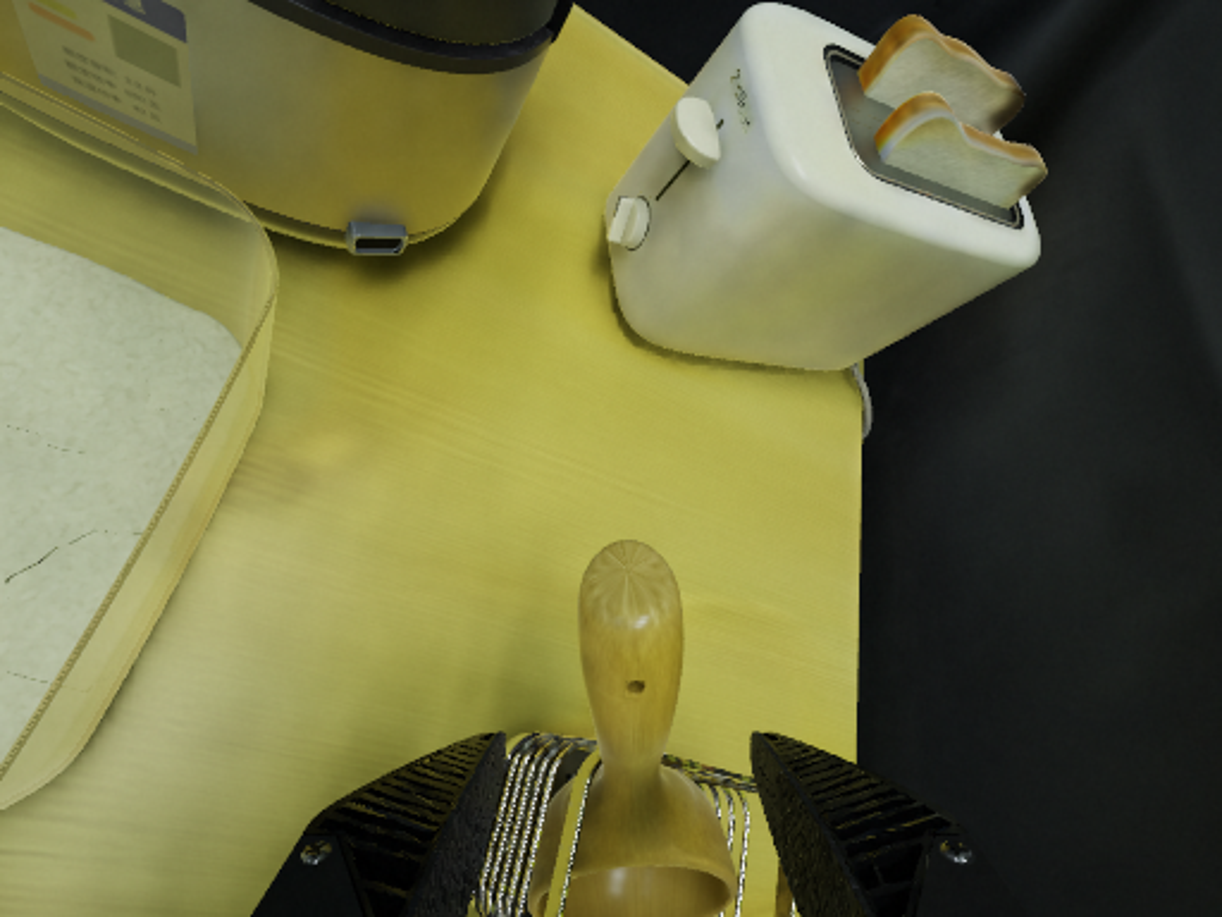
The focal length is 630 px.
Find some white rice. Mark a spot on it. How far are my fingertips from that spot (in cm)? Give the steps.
Where the fingertips would meet: pixel (627, 733), depth ~ 16.9 cm
White rice: pixel (72, 371), depth ~ 24.0 cm
Forward = object depth - fingertip depth = 24.0 - 16.9 = 7.1 cm
Right of the fingertips ~ -21.0 cm
Down from the fingertips ~ -10.7 cm
Straight-line distance = sqrt(forward**2 + right**2 + down**2) = sqrt(7.1**2 + (-21.0)**2 + (-10.7)**2) = 24.6 cm
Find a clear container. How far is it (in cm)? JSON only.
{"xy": [134, 218], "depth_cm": 22.6}
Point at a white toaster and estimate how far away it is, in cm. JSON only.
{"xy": [741, 254], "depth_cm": 33.2}
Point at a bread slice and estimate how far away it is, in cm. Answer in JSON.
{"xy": [908, 146], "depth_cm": 32.1}
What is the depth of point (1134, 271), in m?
0.449
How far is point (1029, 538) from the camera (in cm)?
48.0
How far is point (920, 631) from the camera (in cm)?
52.3
